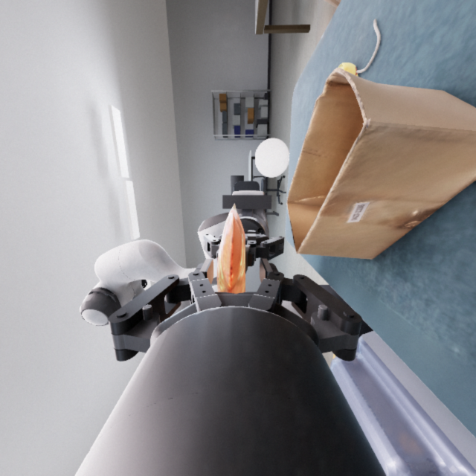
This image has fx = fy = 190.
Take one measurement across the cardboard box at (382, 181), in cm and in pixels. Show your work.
Real size: about 24.6 cm
Endpoints: (366, 258), (404, 86)
Apparent size = sqrt((404 - 366)^2 + (258 - 86)^2) = 176 px
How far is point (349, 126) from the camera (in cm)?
27.4
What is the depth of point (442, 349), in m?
0.231
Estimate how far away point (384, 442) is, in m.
0.303
